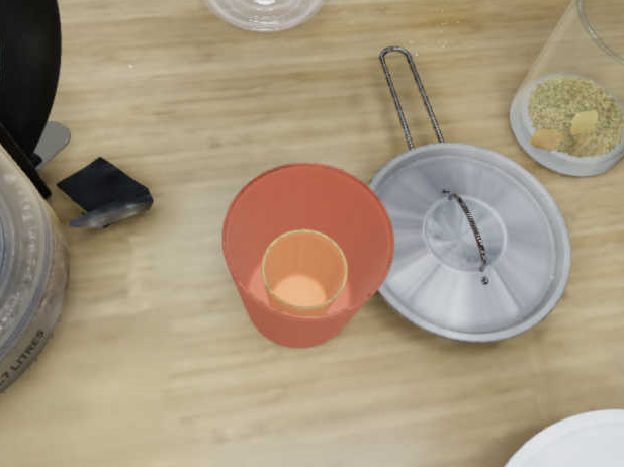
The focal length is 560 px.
In camera coordinates, the small black clip at <127, 197> has a depth of 12.5 inches.
Looking through the camera, the silver pan lid at <509, 273> is about 11.9 inches away.
The vector from point <223, 351> to the small black clip at <127, 197> has a length of 4.0 inches.
The image puts the small orange cup at <309, 286> at a depth of 12.4 inches.
